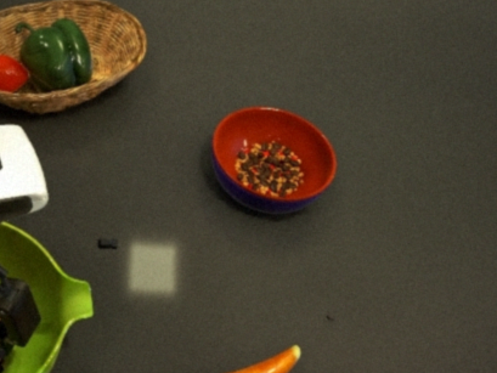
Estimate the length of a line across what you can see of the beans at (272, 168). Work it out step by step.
True size ≈ 7.9 cm
Opposite edges: (238, 155), (303, 181)
Apparent size = √((303 − 238)² + (181 − 155)²) = 70 px
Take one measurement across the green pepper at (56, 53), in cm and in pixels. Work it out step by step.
True size ≈ 7.9 cm
Opposite edges: (20, 60), (89, 48)
Apparent size = √((89 − 20)² + (60 − 48)²) = 70 px
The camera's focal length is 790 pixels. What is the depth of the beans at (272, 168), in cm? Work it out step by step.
Distance from the camera = focal length × true size ÷ apparent size = 790 × 7.9 ÷ 70 = 89.2 cm
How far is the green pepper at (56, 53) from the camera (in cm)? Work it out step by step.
Distance from the camera = focal length × true size ÷ apparent size = 790 × 7.9 ÷ 70 = 89.2 cm
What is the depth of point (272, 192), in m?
0.871
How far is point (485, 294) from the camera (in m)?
0.831
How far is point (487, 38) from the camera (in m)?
1.145
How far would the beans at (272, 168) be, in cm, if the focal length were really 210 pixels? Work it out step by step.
Distance from the camera = focal length × true size ÷ apparent size = 210 × 7.9 ÷ 70 = 23.7 cm
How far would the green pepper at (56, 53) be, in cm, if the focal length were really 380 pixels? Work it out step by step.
Distance from the camera = focal length × true size ÷ apparent size = 380 × 7.9 ÷ 70 = 42.9 cm
